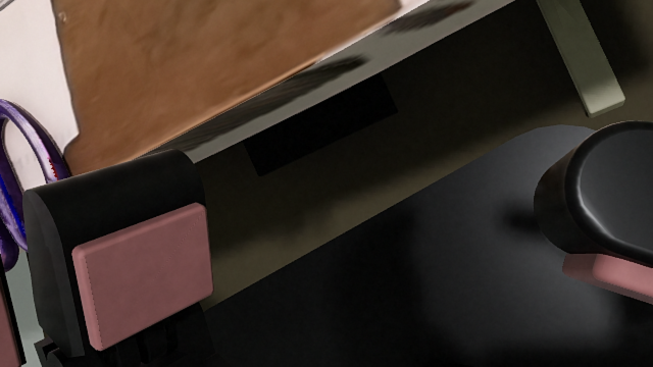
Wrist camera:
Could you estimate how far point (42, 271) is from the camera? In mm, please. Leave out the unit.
95
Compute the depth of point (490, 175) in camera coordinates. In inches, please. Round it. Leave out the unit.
20
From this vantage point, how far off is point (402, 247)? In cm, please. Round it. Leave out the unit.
55
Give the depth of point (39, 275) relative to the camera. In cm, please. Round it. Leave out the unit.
10
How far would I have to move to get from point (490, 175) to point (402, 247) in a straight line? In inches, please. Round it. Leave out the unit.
4
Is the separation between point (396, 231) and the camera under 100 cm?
yes
